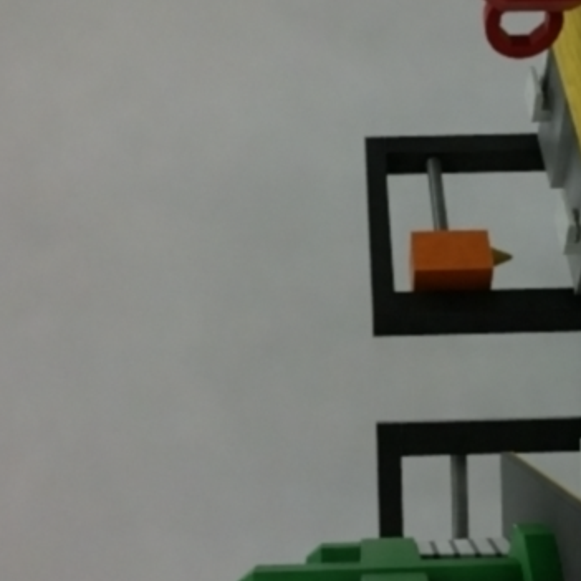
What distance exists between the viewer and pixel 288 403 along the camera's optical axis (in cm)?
58.2

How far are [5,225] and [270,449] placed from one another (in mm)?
233

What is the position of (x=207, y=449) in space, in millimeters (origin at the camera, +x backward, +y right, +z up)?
(-573, -49, -95)

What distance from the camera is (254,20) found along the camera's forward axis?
70.3cm

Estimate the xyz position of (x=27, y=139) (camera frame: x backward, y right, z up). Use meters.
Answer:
(-0.673, -0.176, 0.100)

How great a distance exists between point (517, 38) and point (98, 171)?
0.37 m

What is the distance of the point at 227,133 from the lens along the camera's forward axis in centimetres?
66.5

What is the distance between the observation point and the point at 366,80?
2.218 feet

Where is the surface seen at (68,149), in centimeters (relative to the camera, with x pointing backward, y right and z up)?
(-66.8, -14.8, 9.4)

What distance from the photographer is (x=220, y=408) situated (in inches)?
22.97

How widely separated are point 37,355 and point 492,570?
0.45m

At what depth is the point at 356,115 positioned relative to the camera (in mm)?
665

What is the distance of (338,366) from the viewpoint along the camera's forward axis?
0.59 meters

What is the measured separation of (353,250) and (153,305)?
13.2cm

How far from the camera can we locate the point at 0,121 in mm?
680

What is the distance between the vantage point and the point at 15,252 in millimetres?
638
